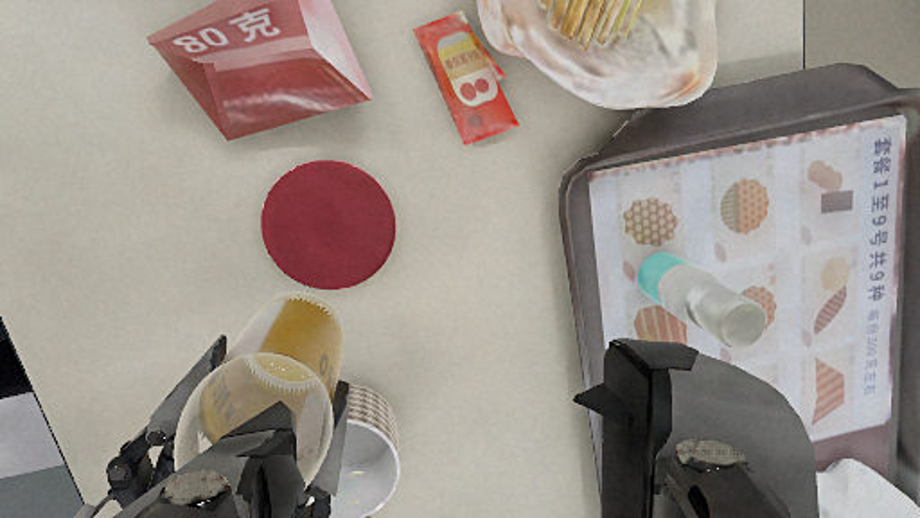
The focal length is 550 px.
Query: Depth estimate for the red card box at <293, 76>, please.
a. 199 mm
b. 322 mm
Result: b
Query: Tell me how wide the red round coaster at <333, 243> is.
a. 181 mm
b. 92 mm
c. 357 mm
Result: b
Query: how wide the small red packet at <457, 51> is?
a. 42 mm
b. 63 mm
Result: a
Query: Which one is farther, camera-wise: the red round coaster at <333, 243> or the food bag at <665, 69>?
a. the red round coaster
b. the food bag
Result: a
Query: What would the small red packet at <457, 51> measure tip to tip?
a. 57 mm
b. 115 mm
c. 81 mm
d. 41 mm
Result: c
